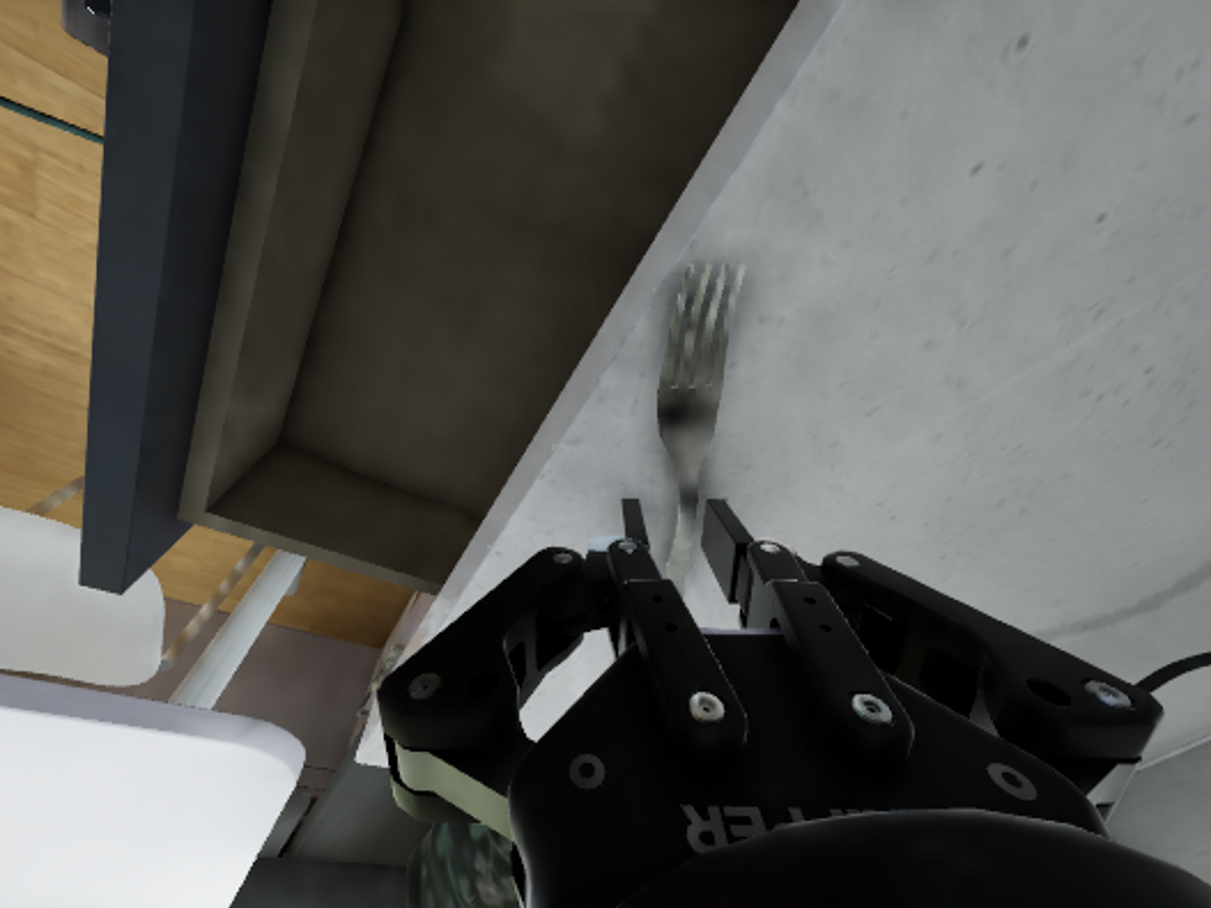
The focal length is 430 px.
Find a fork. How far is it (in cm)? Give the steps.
Pixel: (679, 435)
Opposite edges: (657, 420), (714, 430)
Span in pixels = √((714 − 657)² + (430 − 420)²) = 58 px
Physical span ≈ 2.2 cm
Distance = focal length × physical span / span in pixels = 430 × 2.2 / 58 = 16.3 cm
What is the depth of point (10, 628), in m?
0.678
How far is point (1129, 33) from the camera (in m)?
0.110
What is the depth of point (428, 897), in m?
1.128
